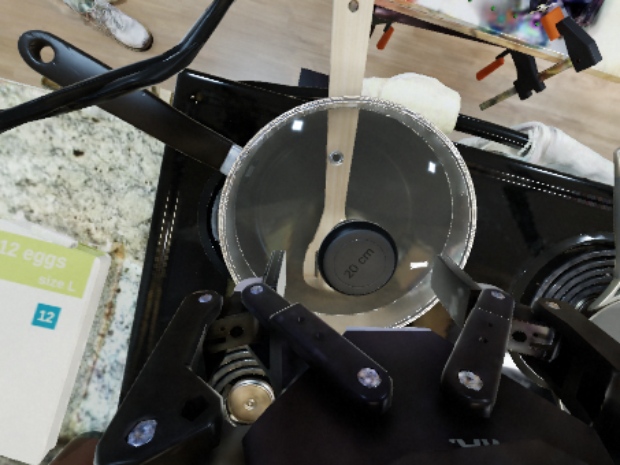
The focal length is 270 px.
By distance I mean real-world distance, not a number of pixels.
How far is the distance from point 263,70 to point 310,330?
4.252 feet

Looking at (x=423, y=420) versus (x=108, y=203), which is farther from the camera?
(x=108, y=203)

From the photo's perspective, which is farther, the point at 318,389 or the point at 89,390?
the point at 89,390

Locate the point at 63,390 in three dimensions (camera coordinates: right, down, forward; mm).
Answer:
(-315, 201, 376)

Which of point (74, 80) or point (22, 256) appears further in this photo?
point (22, 256)

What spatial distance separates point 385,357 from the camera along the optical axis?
0.269 feet

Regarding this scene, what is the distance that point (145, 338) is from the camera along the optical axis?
0.364m

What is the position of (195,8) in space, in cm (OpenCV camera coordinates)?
(-47.5, -93.9, 108.9)

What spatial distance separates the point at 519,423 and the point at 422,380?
0.072 feet

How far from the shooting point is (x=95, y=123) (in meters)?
0.369

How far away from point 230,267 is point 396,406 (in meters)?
0.176

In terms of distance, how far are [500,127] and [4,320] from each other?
2.340 feet

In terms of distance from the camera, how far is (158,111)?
22.2cm

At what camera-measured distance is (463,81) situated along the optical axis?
3.694 ft

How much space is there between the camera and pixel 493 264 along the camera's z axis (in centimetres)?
34.6

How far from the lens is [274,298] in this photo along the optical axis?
104 millimetres

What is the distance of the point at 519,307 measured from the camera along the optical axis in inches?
4.32
